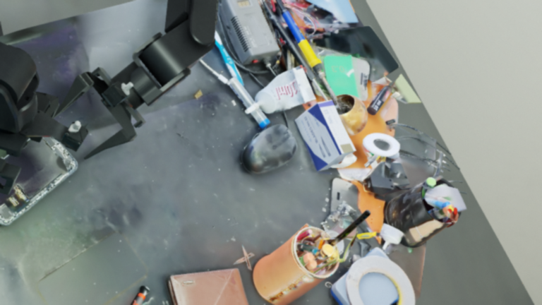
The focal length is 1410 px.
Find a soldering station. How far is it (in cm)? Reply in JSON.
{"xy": [253, 28], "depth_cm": 231.6}
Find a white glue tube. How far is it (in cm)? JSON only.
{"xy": [296, 93], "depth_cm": 233.6}
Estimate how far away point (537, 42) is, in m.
3.264
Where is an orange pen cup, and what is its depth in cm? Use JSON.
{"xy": [296, 280], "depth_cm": 208.2}
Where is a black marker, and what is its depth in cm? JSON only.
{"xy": [376, 104], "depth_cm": 241.2}
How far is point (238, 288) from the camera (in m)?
2.112
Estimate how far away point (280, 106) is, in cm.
229.3
